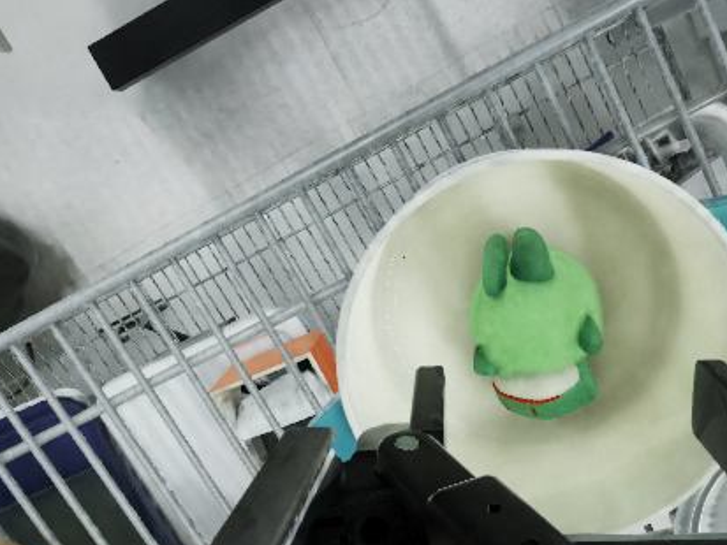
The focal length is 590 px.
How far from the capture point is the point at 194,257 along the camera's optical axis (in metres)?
1.026

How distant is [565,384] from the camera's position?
0.653ft

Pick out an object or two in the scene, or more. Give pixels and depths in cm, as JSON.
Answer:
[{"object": "green plush toy", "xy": [548, 303], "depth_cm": 18.6}]

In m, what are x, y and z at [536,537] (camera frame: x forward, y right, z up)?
(0.081, 0.025, -0.037)

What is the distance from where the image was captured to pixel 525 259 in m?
0.183

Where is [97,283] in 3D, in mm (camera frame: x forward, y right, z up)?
(243, -103, -4)

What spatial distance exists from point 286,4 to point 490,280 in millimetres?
834

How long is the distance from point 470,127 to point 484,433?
74.2 cm

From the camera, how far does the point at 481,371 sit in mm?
208

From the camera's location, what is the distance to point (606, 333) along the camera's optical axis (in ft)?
0.723

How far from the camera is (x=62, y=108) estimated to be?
0.992 meters

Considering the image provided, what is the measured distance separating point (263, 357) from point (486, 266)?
0.517 meters

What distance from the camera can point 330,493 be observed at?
10.9cm

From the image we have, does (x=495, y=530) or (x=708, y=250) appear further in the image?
(x=708, y=250)

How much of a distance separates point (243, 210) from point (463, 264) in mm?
86

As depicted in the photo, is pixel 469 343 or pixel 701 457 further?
pixel 469 343

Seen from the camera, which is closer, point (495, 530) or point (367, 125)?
point (495, 530)

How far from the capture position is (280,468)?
0.104 meters
